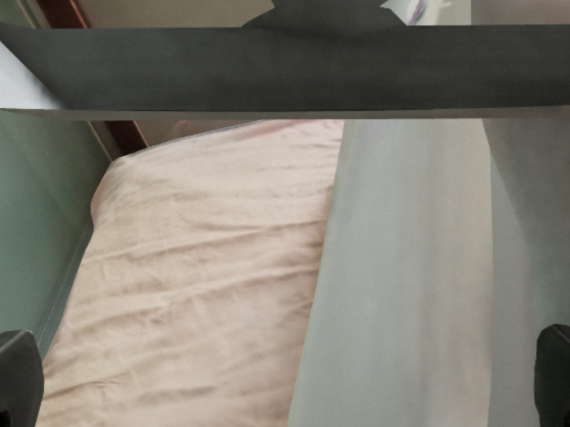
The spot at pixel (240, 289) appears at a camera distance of 21.7 in.
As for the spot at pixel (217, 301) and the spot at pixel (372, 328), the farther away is the spot at pixel (217, 301).
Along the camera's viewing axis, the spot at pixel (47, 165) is 51.9 in out.
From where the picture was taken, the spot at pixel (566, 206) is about 4.0 in away.
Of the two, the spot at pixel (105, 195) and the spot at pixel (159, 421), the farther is the spot at pixel (105, 195).
